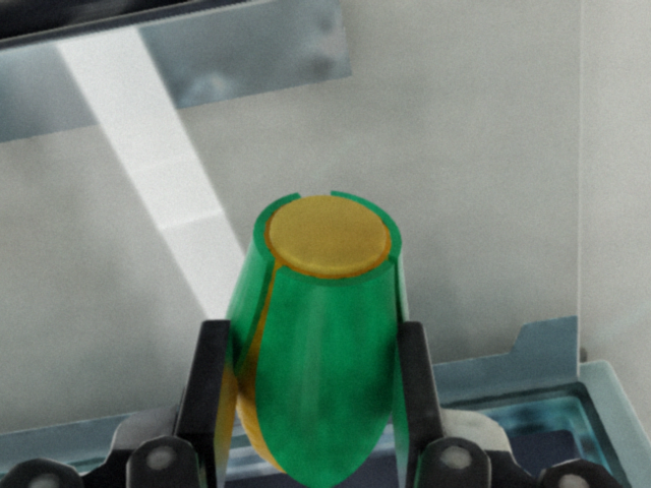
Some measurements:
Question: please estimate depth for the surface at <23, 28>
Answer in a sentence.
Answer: It's about 0.198 m away.

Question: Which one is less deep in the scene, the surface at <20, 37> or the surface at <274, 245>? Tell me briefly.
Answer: the surface at <274, 245>

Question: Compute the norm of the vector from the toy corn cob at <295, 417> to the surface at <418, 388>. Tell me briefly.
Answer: About 0.030 m, straight-line.

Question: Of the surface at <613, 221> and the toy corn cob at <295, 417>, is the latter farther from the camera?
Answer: no

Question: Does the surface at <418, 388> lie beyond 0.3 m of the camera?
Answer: no

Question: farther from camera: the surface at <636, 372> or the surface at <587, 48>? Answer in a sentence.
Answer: The surface at <636, 372> is further.

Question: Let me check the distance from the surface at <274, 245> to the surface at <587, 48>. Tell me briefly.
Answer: 0.133 m

